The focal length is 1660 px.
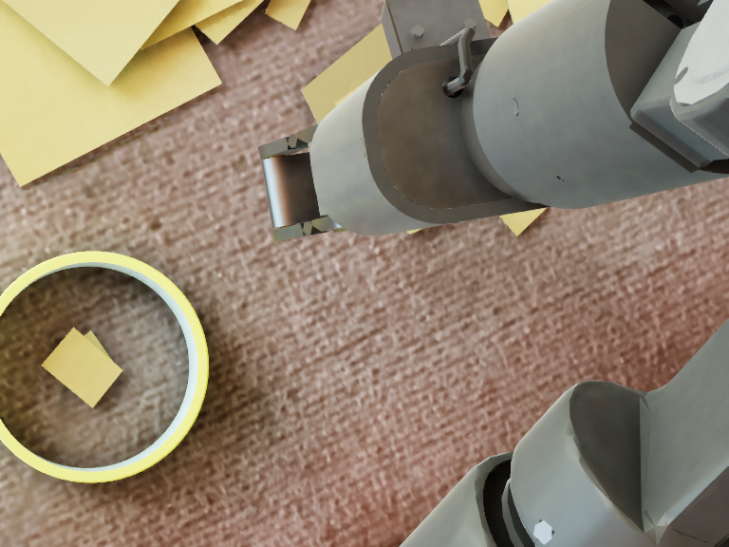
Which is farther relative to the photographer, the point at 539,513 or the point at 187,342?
the point at 187,342

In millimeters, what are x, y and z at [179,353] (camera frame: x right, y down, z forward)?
(-70, 31, 633)

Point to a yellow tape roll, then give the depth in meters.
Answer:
[191,407], 0.608 meters

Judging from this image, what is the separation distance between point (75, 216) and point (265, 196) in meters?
0.07

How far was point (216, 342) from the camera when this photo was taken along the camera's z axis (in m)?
0.64

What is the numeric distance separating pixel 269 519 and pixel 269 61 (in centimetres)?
17.8

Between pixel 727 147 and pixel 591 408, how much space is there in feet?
0.23

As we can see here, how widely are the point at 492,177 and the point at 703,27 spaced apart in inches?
4.98

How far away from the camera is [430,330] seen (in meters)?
0.66

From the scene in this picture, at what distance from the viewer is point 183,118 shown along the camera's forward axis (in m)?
0.64

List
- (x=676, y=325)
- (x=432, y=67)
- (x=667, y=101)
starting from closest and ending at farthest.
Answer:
(x=667, y=101) < (x=432, y=67) < (x=676, y=325)

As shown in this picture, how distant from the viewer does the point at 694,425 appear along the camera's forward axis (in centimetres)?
30.9

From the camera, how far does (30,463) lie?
1.947 feet

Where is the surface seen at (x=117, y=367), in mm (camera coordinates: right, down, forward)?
(-93, 35, 622)

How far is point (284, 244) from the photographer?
0.65m

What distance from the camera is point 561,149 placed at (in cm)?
34.4

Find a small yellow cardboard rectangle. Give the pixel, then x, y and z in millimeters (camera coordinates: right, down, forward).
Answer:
(77, 375), at (-107, 38, 618)

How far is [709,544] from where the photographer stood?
29.8cm

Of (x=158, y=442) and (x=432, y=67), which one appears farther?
(x=158, y=442)
